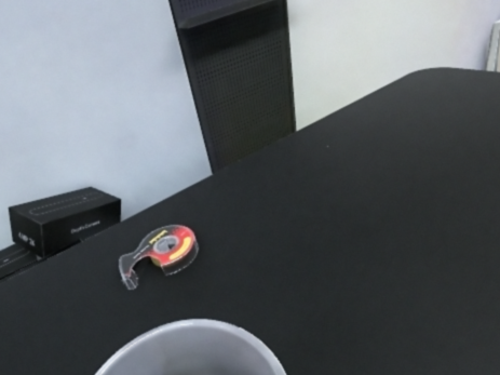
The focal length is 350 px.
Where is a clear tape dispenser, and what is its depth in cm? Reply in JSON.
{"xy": [163, 248], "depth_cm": 39.4}
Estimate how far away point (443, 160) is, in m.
0.427
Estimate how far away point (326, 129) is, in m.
0.557
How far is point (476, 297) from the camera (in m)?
0.276
